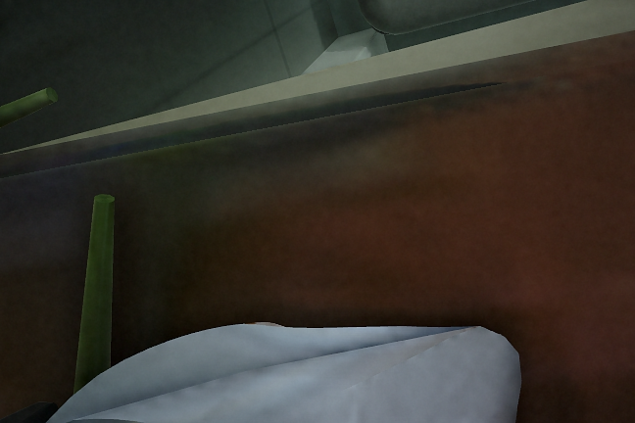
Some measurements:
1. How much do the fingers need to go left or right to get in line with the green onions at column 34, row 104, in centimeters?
left 5.5 cm
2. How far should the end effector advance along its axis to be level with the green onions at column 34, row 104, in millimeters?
around 35 mm
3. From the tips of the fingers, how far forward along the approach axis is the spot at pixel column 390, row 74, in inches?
around 1.8 in
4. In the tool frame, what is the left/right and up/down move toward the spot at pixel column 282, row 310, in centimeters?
left 0.7 cm, up 2.0 cm
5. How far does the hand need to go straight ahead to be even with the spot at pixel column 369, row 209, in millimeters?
around 7 mm
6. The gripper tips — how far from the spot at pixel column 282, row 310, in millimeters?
around 23 mm
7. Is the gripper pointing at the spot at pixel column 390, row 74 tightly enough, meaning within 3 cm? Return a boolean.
false
